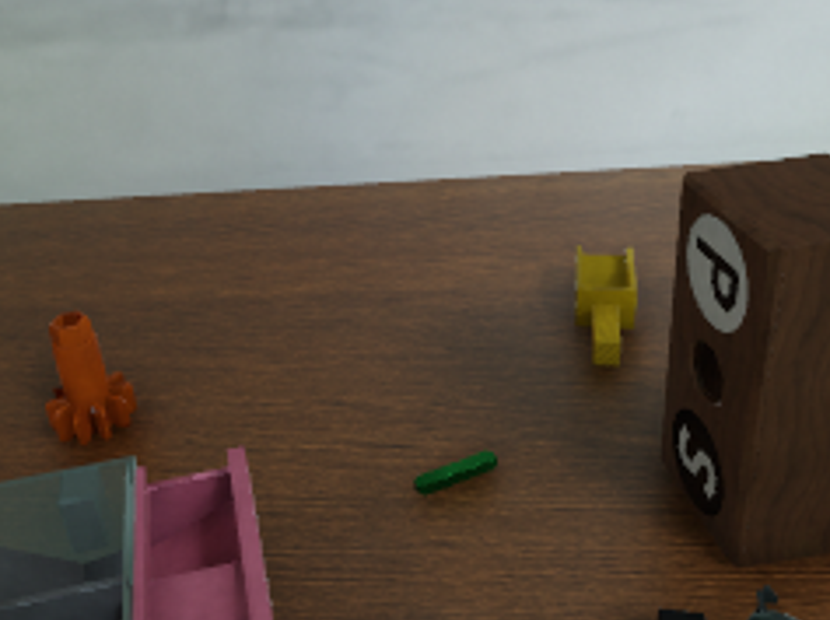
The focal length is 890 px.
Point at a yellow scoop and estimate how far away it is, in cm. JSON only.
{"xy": [597, 306], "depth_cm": 43.3}
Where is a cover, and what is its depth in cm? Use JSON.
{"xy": [789, 250], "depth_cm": 25.0}
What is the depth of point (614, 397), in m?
0.393
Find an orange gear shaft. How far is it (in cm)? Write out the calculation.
Pixel: (99, 397)
Endpoints: (89, 440), (94, 329)
Size in pixels = sqrt((94 - 89)^2 + (440 - 329)^2) = 111 px
True size ≈ 5.2 cm
Distance from the camera = focal length * true size / size in pixels = 890 * 5.2 / 111 = 41.7 cm
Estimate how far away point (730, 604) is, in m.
0.293
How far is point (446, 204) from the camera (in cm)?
58.7
